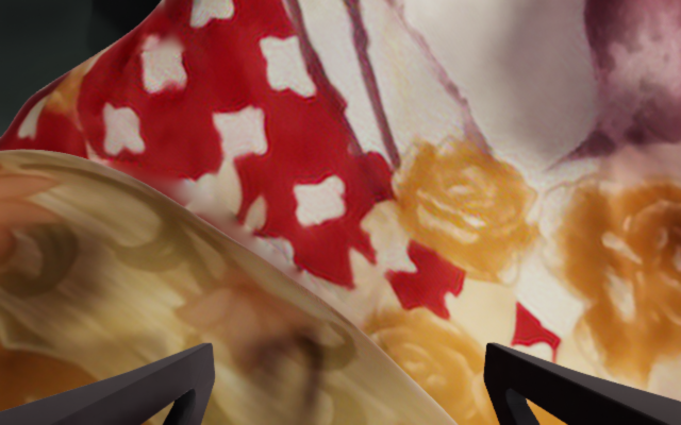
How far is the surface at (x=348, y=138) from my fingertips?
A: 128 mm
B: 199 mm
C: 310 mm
B
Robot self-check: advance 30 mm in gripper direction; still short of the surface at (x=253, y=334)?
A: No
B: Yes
B
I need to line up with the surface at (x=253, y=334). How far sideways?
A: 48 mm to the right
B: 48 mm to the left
B
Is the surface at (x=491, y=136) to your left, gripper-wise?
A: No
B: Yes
A
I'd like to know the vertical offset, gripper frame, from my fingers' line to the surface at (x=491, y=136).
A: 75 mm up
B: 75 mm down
A
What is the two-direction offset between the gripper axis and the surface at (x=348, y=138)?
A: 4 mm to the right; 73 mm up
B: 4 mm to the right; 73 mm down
A
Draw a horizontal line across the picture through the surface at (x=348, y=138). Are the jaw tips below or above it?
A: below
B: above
A
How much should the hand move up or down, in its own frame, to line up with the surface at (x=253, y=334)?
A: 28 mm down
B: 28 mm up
A
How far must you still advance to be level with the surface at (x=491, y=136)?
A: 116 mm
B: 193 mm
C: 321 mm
B
